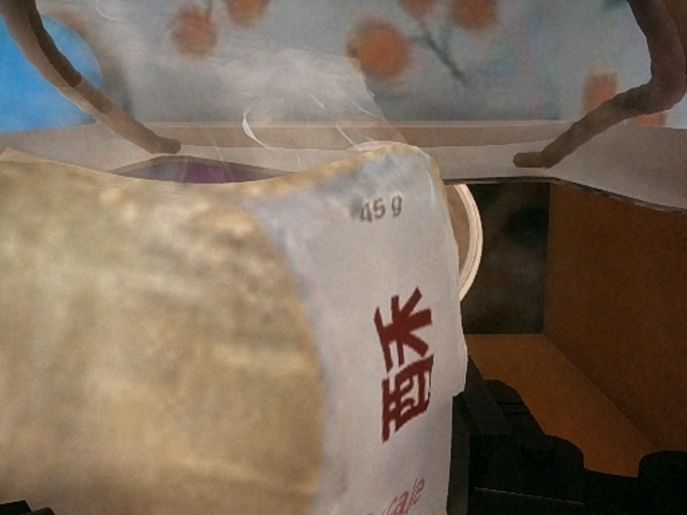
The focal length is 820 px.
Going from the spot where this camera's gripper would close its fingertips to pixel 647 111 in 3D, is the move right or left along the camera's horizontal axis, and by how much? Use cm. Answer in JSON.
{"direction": "right", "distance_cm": 4.2}

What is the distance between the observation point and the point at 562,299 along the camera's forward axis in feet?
1.24

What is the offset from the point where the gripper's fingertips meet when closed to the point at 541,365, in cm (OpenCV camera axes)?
(9.4, 1.9, 21.2)

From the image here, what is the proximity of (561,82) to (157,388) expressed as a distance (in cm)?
33.4

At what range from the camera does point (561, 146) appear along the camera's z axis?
0.474ft

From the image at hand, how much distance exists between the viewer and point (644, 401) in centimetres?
27.7

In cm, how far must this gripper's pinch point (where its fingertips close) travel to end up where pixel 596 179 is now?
9.3

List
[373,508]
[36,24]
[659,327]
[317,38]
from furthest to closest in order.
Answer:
[317,38], [659,327], [373,508], [36,24]

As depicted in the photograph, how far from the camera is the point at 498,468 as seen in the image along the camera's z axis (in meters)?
0.11

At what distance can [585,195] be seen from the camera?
0.33 meters

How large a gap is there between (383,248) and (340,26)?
0.29 metres

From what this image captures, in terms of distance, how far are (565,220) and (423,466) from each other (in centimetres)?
25.8

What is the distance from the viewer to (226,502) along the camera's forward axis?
0.10 metres

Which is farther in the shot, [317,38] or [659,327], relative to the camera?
[317,38]

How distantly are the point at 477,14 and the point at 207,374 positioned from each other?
0.32 metres

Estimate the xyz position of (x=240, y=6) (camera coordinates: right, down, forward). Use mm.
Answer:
(-48, -117, 382)

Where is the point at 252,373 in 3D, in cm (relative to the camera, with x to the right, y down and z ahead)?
(-1.1, 1.4, 10.0)

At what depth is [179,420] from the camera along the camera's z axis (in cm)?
10.0

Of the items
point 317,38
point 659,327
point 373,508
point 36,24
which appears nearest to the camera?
point 36,24

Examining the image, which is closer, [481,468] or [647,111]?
[647,111]

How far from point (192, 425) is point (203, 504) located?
0.01 metres

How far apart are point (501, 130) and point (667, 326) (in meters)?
0.14

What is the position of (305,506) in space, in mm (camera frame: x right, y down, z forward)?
(-5, 32, 106)

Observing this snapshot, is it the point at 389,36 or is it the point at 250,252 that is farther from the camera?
the point at 389,36

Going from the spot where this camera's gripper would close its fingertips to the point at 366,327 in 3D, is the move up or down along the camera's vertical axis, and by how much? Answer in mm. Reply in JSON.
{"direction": "up", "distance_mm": 20}

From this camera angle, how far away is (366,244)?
114 mm

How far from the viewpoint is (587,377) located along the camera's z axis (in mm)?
348
